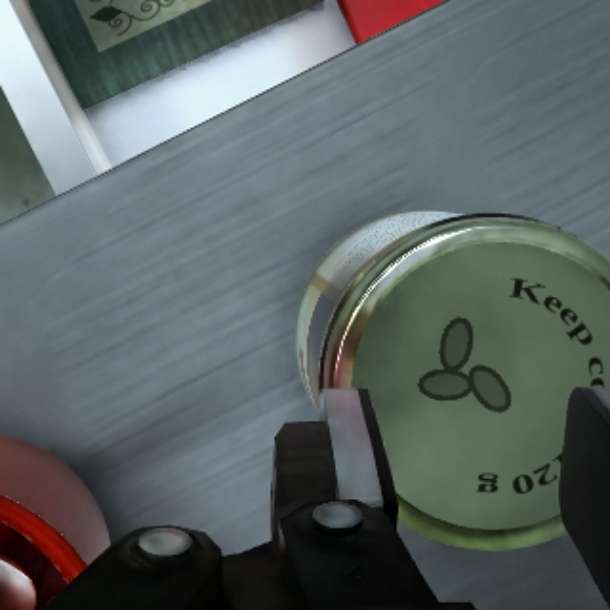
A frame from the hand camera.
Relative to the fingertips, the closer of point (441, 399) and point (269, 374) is point (441, 399).
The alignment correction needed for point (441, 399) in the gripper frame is 1.2 cm right and 2.5 cm down.
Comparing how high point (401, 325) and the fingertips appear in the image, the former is higher.
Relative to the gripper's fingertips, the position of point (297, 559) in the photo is lower.
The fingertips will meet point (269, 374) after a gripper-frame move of 2.2 cm left, 5.5 cm down and 16.5 cm forward.
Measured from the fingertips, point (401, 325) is 8.3 cm away.
